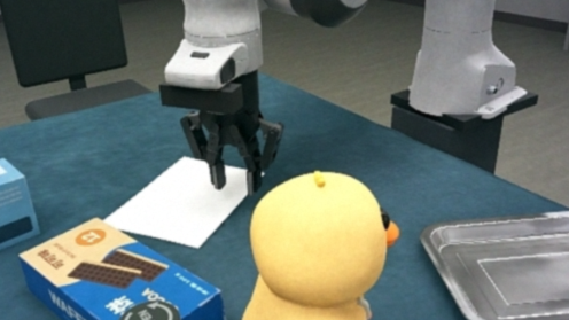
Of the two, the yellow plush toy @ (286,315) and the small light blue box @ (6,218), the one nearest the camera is the yellow plush toy.
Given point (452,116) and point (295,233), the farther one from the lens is point (452,116).
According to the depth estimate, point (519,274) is 605 mm from the camera.
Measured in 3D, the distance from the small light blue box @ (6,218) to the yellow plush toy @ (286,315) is 433 mm.
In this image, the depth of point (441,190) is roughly 773 mm.
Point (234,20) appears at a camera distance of 609 mm.
